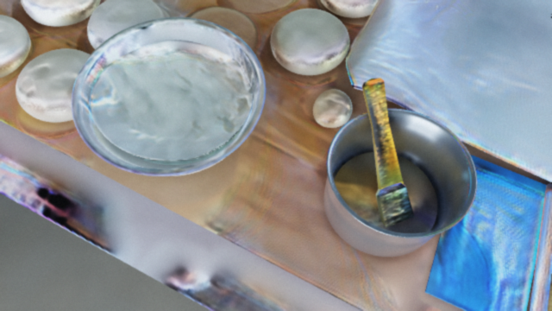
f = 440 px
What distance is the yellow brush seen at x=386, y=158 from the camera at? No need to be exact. It's about 44 cm away.
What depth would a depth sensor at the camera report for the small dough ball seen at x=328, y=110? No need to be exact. 52 cm, roughly.
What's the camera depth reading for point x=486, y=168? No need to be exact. Roughly 50 cm from the viewpoint.
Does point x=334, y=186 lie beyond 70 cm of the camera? No.
